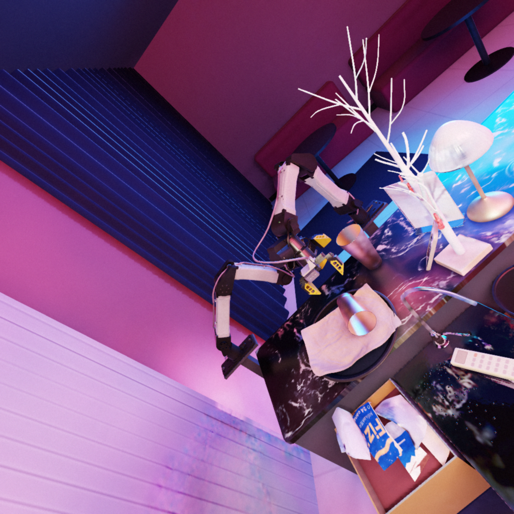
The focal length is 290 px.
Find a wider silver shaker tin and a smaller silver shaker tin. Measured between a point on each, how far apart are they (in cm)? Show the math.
Wider silver shaker tin: at (354, 244), depth ≈ 93.7 cm
Smaller silver shaker tin: at (353, 312), depth ≈ 84.8 cm
Difference across the image ≈ 20.7 cm
Depth difference = 93.7 - 84.8 = 8.9 cm
Distance = sqrt(difference across the image^2 + depth difference^2) = sqrt(20.7^2 + 8.9^2) = 22.5 cm
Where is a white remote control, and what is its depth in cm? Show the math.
Pixel: (487, 360)
Opposite edges: (481, 372), (486, 353)
Span in pixels = sqrt((486 - 481)^2 + (372 - 353)^2) = 20 px
Actual span ≈ 4.6 cm
Depth = focal length * actual span / span in pixels = 290 * 4.6 / 20 = 66.7 cm
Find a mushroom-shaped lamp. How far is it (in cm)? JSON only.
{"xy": [469, 138], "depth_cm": 67.8}
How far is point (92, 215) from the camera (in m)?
1.738
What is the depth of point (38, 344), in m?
1.121
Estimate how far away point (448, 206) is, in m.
0.863
